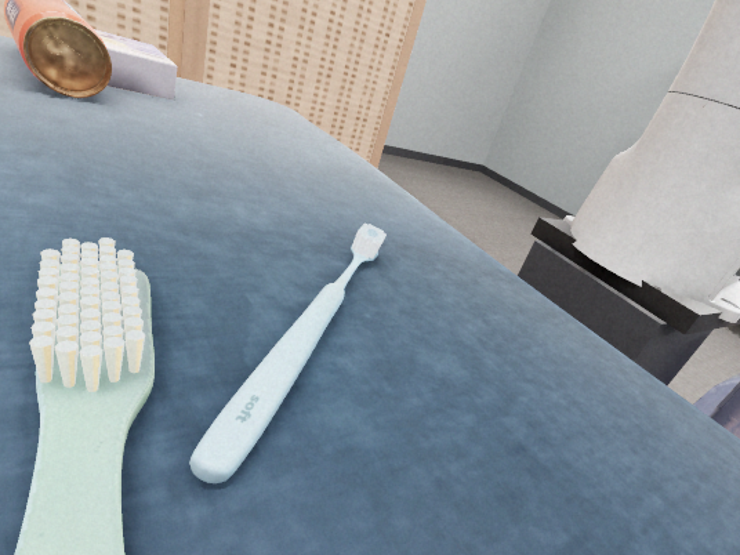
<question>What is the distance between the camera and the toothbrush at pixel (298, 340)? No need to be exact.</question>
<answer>7 inches</answer>
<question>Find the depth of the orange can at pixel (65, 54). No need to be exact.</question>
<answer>14 inches</answer>
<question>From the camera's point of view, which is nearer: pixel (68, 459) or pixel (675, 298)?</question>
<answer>Pixel (68, 459)</answer>
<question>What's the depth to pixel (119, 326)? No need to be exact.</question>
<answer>5 inches</answer>
